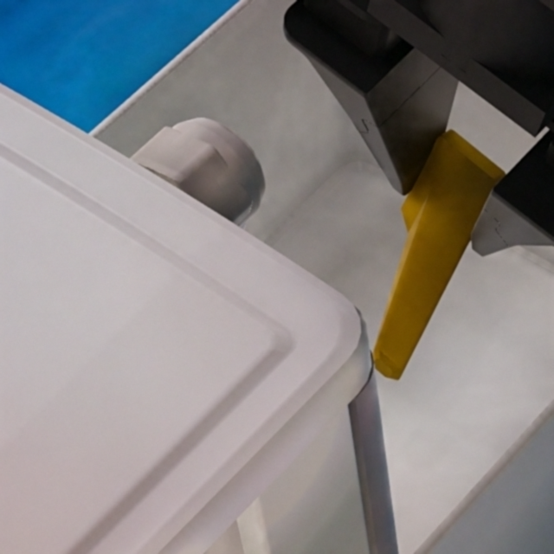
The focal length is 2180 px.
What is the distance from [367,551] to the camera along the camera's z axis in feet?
1.47

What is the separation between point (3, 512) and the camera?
0.39m

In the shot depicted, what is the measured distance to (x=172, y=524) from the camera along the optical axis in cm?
38.2

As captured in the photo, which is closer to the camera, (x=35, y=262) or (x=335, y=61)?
(x=35, y=262)

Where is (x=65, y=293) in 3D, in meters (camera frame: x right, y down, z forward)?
(-0.040, 0.003, 0.417)

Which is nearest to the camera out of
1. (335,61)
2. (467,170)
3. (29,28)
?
(335,61)

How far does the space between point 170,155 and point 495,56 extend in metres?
0.07

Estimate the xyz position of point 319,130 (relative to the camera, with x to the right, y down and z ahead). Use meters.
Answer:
(0.013, -0.045, 0.668)

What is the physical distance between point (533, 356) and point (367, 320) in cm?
5.1

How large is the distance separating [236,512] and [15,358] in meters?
0.05

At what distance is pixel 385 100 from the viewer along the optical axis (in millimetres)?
523

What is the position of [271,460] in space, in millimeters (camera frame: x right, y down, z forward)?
(-1, 33, 395)

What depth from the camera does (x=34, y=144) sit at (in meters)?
0.45

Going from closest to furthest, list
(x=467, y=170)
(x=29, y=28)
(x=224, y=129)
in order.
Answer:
(x=224, y=129) → (x=467, y=170) → (x=29, y=28)

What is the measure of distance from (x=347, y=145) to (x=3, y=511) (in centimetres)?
31.5

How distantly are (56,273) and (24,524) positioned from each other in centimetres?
5.7

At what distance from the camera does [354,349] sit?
403mm

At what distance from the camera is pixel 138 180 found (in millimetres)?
435

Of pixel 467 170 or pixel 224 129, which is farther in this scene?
pixel 467 170

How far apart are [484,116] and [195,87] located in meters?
0.08

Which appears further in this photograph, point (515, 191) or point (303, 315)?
point (515, 191)

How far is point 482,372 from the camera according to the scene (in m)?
0.63

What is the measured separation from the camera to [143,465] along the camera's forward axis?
0.39 meters
